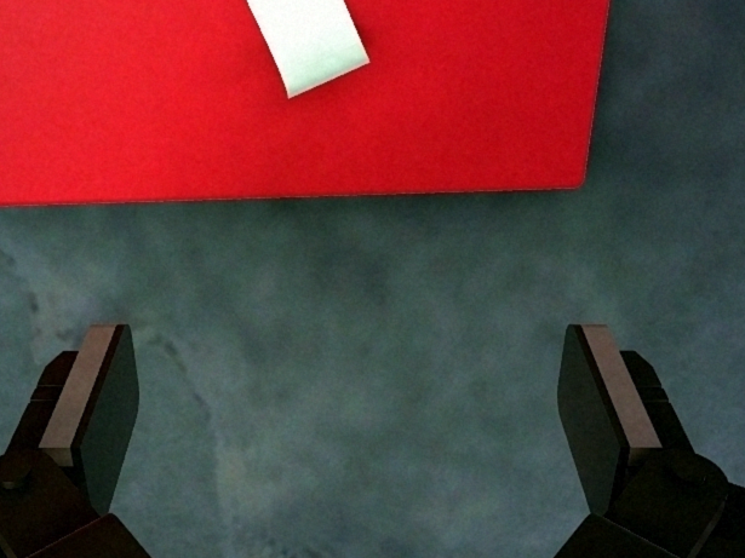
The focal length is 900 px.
how far do I still have to push forward to be even with pixel [526, 56]
Approx. 4.2 centimetres.
In the wrist-mounted camera's picture, how far above or below the tool's aim does pixel [72, 182] appear?
Up: 2.3 centimetres.
Tell me how to nudge the arm so it's aiming right at pixel [526, 56].
Right: 3.9 centimetres, then up: 4.7 centimetres.
Check whether pixel [72, 182] lies right of the TCP. Write 1 for yes and 0 for no.
0
